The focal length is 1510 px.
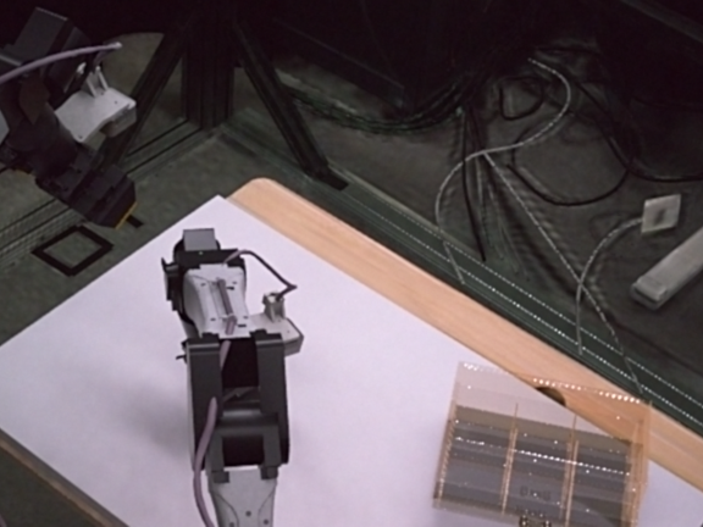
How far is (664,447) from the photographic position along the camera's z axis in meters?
1.876

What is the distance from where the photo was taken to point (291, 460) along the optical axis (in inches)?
69.99

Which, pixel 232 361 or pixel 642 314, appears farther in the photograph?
pixel 642 314

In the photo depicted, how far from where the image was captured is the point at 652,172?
329.0 cm

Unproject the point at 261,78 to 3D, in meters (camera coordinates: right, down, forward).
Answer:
(-0.183, -0.378, 3.076)

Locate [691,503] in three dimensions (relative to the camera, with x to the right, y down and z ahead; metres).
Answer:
(0.401, 0.283, 1.787)

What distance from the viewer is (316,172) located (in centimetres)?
311.1

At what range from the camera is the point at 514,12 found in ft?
11.030

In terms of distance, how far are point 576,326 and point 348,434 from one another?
112.3 cm

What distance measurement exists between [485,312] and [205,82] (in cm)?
130.5

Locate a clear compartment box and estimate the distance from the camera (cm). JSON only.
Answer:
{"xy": [497, 417], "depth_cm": 172.0}

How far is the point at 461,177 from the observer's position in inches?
126.96

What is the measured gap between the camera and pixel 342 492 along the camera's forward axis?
1.750m

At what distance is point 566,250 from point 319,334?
1242 mm

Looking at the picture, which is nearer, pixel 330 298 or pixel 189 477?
pixel 189 477

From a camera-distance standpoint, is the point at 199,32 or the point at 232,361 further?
the point at 199,32

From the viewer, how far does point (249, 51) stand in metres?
3.069

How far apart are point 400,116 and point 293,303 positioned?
54.29 inches
